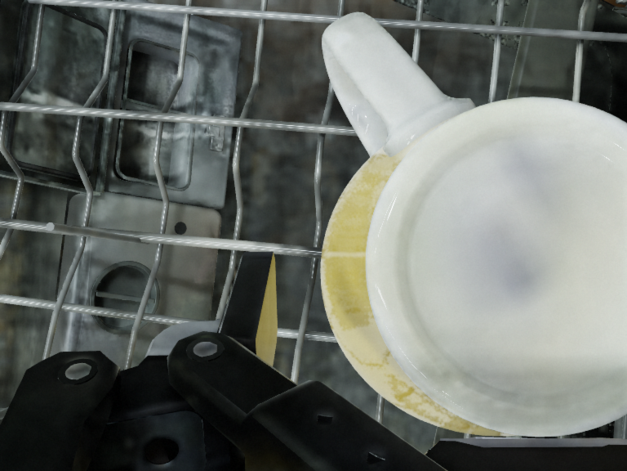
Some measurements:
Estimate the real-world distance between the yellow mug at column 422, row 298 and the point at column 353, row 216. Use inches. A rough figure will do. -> 1 inch
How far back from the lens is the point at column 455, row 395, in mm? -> The depth is 129 millimeters.
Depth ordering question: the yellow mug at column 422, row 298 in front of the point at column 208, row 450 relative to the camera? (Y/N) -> N
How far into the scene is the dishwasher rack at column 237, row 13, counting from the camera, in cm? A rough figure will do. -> Somewhere near 28 centimeters.
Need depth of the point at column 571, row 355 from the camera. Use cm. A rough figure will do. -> 13 centimeters, roughly.
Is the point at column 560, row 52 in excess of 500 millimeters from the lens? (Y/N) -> N
